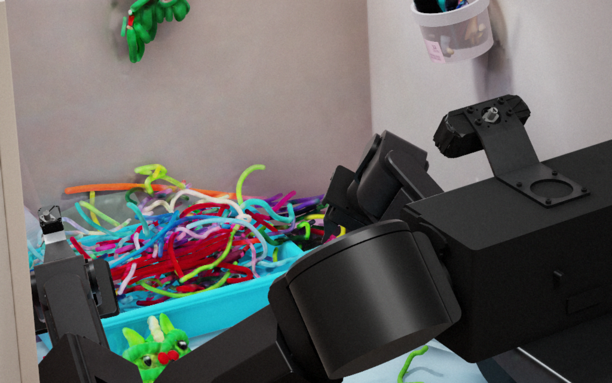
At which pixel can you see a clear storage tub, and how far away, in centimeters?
(451, 33), 246.5 centimeters

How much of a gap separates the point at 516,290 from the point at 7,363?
0.46 m

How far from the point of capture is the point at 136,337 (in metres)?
2.54

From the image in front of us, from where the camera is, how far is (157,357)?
2.52 metres

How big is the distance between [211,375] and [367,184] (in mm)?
572

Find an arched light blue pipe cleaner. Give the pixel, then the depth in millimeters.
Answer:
[240,221], 2622 millimeters

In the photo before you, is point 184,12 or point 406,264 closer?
point 406,264

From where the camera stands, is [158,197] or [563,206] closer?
[563,206]

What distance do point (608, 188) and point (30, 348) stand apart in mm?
556

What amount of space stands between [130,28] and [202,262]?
1.052ft

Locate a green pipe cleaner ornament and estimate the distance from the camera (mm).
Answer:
[150,10], 2617 mm

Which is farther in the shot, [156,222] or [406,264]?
[156,222]

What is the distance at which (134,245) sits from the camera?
267.9 centimetres

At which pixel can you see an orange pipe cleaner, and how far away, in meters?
[77,190], 2.717 meters

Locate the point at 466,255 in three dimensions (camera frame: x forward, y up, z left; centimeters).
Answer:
(178.4, -5.7, -14.2)

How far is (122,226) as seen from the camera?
2.69 metres

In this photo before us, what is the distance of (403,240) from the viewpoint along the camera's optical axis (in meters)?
1.78

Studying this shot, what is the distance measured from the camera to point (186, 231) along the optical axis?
8.633 ft

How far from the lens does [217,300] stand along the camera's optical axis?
261.9 centimetres

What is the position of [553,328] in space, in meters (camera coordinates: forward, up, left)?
(1.867, -0.127, -0.228)

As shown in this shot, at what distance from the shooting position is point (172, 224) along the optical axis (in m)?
2.65
